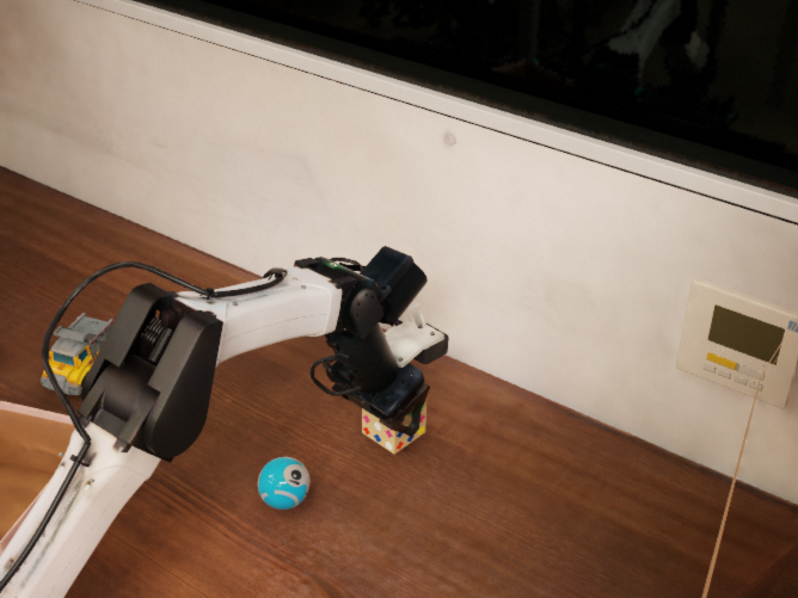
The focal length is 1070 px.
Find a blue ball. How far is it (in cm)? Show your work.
Pixel: (292, 487)
Opposite edges: (258, 483), (310, 483)
Apparent size = 310 − 258 = 52 px
Actual size ≈ 5.8 cm
Depth = focal length × actual size / apparent size = 1070 × 5.8 / 52 = 119.3 cm
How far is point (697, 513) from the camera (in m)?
1.24
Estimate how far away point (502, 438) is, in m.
1.33
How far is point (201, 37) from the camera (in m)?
1.45
